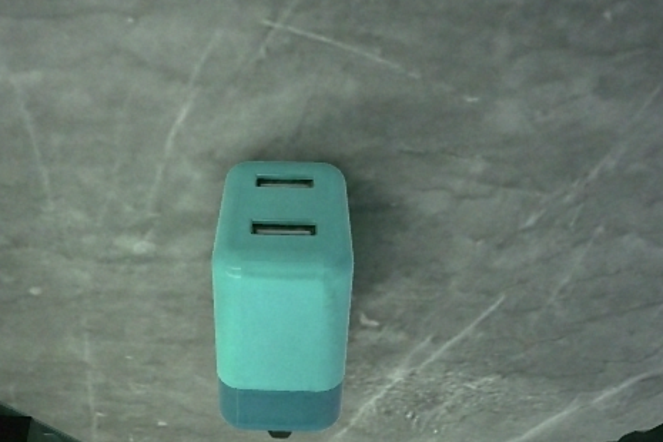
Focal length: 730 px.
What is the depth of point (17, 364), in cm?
20.4
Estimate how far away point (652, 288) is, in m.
0.183
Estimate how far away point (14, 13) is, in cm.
14.9
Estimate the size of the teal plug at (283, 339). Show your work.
Actual size ≈ 5.9 cm
Endpoints: (283, 161), (283, 438)
Apparent size = 438 − 161 = 277 px
